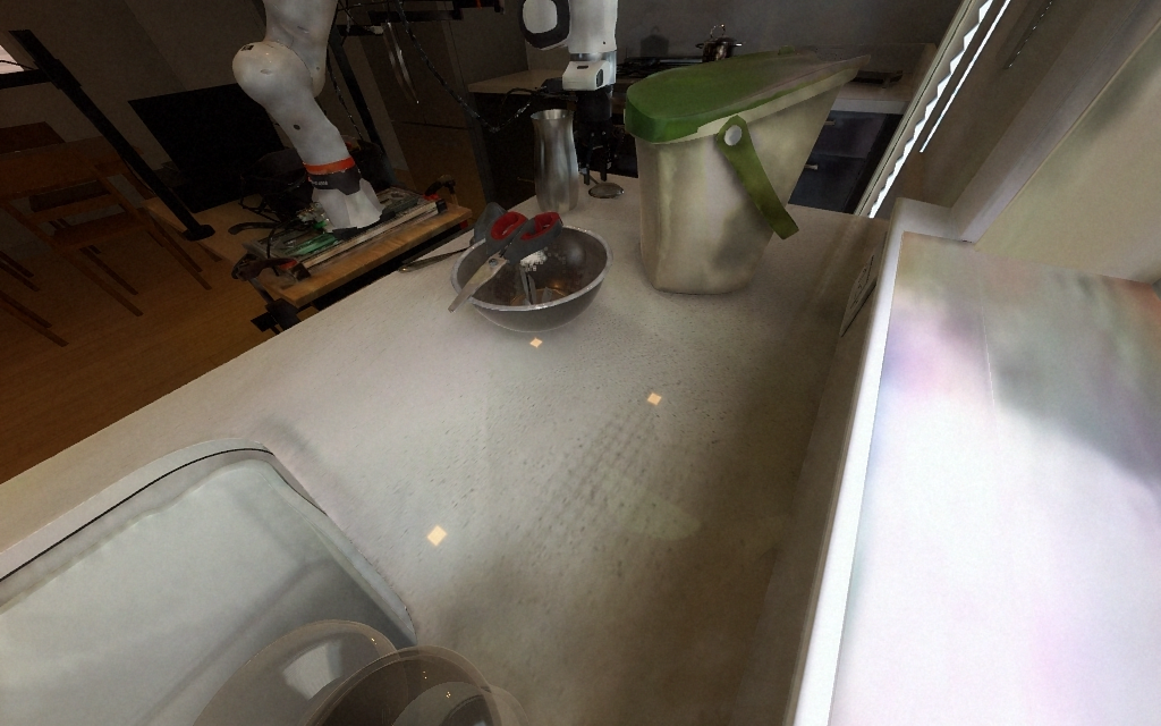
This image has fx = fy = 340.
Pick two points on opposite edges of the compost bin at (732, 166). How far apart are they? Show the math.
Physical size ≈ 24.2 cm
Edge pixels: (742, 55), (767, 243)
Size in the image = √((767 − 742)² + (243 − 55)²) = 190 px
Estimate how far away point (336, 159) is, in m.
0.885
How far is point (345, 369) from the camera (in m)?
0.418
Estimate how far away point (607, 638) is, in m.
0.227
